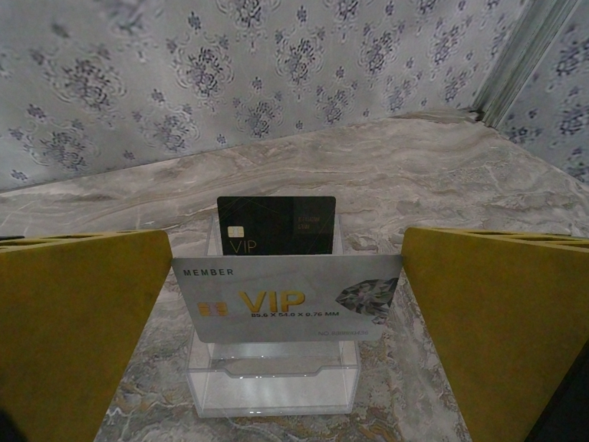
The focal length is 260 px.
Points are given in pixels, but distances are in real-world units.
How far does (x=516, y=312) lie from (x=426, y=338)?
17.7cm

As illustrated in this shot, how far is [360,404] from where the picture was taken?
0.554ft

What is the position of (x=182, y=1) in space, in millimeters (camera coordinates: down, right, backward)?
(-206, -105, -241)

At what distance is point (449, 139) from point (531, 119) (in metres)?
0.181

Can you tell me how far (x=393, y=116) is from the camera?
433 millimetres

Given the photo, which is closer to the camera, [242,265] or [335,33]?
[242,265]

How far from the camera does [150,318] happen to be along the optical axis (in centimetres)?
20.3

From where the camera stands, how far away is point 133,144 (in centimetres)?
31.5

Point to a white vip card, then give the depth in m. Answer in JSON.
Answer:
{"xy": [280, 307], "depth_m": 0.108}

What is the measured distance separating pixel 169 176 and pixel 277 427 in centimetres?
28.1

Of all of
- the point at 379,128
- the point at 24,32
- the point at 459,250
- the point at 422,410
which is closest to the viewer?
the point at 459,250

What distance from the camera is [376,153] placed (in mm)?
359

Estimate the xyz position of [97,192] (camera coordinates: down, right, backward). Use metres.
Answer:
(-0.032, -0.227, -0.296)

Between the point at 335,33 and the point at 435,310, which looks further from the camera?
the point at 335,33

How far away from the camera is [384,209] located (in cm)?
28.7

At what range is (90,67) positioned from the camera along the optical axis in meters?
0.250

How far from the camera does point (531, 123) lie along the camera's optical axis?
17.14 inches

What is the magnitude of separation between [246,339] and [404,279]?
16.3 centimetres
